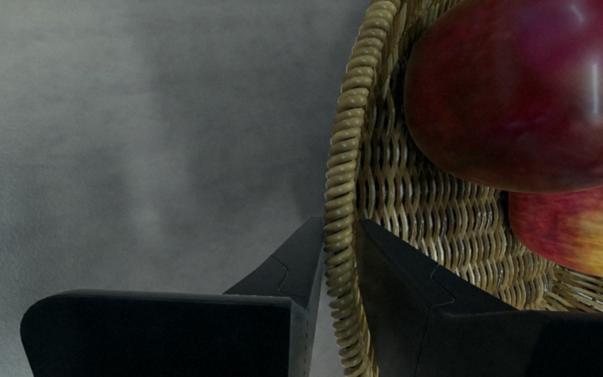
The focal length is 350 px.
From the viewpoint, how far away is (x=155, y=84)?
126mm

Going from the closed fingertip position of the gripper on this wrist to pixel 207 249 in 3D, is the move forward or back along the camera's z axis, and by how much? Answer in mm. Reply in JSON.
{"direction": "forward", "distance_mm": 24}

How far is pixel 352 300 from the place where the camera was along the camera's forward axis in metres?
0.090

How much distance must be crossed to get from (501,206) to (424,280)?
0.149 metres

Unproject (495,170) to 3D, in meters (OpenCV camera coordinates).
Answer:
(0.063, -0.006, 0.114)

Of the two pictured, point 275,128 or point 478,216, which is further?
point 478,216

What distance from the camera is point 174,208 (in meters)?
0.129

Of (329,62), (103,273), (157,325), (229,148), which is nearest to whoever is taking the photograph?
(157,325)

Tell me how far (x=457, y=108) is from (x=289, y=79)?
0.071 m

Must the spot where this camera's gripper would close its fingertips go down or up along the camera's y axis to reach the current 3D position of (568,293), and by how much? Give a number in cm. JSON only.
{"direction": "down", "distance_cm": 5.1}

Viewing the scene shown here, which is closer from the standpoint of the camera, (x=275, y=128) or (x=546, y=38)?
(x=546, y=38)

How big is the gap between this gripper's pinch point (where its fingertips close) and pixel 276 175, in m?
0.047

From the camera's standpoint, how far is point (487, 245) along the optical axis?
0.184 m

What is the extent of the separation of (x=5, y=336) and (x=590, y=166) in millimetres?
177

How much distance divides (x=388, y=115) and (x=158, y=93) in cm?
9.1

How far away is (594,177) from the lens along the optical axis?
10.1cm

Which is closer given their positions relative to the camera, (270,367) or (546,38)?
(270,367)

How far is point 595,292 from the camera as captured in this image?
21.6 cm

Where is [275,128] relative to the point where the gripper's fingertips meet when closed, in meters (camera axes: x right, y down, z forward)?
(-0.022, -0.040, 0.037)

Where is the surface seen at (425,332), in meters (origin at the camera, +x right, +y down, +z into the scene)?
(0.021, 0.025, 0.060)

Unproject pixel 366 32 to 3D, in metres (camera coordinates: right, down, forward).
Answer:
(0.017, -0.040, 0.091)

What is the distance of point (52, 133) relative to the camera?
0.112 m

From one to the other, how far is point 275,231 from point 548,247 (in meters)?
0.128

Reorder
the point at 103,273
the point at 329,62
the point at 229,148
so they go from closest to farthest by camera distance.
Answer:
the point at 103,273
the point at 229,148
the point at 329,62

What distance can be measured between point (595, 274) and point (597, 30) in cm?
12.1

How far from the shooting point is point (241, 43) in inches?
5.56

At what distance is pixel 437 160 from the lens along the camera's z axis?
0.134 metres
